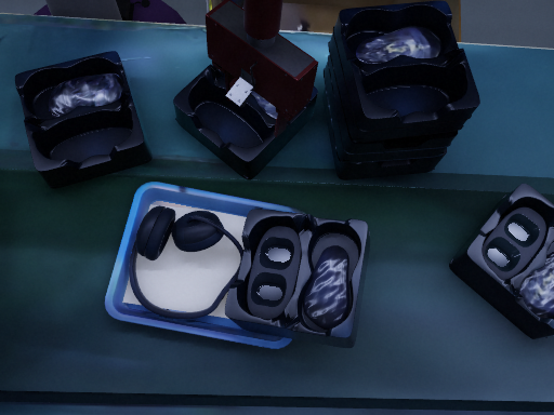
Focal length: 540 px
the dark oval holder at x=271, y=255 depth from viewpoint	0.937 m
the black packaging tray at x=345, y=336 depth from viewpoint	0.809 m
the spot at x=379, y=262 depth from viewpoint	1.005 m
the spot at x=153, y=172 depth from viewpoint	1.033 m
